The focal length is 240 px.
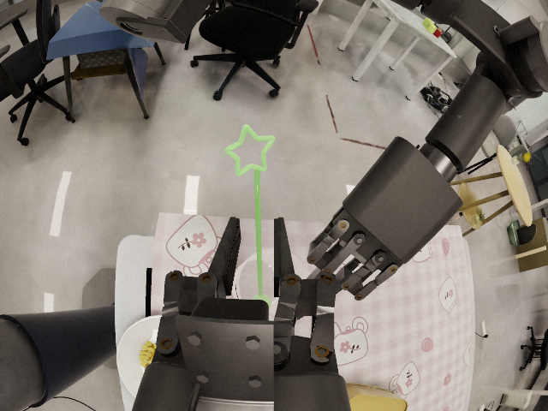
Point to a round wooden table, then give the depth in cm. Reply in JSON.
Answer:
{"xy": [525, 205], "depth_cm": 96.9}

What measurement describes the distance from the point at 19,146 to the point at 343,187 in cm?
223.3

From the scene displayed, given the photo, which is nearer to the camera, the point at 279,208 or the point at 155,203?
the point at 155,203

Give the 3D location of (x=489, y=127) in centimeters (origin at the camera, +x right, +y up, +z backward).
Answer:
(19.0, 6.9, -14.0)

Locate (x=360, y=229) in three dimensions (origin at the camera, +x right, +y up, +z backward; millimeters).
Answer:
(77, -22, -201)

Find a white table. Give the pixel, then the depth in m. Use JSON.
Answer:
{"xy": [404, 21], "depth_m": 1.212}

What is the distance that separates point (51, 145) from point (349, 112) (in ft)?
6.999

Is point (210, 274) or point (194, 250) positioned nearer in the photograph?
point (210, 274)

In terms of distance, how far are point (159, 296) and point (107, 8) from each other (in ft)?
1.109

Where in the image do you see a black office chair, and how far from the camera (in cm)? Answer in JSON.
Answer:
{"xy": [269, 20], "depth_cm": 116.1}

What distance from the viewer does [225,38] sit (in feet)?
3.372

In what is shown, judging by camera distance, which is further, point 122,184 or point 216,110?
point 216,110

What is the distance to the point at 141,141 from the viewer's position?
1.169 meters

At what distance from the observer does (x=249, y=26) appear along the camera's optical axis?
1.092 metres

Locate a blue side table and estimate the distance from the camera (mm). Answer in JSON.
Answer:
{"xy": [76, 32], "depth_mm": 624}

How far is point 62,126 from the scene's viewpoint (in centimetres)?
104.2

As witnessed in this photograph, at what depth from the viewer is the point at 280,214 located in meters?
1.248

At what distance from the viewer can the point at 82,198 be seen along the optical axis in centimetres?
97.2

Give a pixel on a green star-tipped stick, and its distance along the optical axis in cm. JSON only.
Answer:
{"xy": [256, 171], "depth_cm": 19.6}

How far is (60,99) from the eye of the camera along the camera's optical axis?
1.086 m

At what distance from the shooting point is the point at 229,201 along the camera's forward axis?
3.927 ft

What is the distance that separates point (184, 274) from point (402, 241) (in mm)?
280
